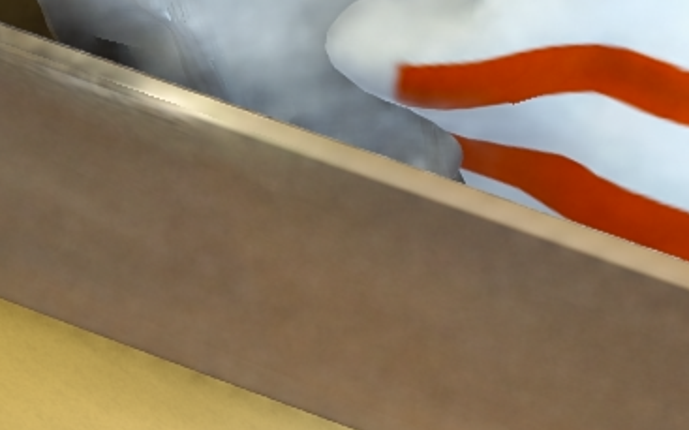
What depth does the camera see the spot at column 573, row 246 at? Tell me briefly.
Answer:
17.3 centimeters from the camera.
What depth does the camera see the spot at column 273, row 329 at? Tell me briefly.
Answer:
31.1 centimeters from the camera.
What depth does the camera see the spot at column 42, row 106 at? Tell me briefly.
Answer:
21.2 centimeters from the camera.
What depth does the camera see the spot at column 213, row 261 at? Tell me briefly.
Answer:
26.9 centimeters from the camera.
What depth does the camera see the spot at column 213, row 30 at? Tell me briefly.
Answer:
20.3 centimeters from the camera.
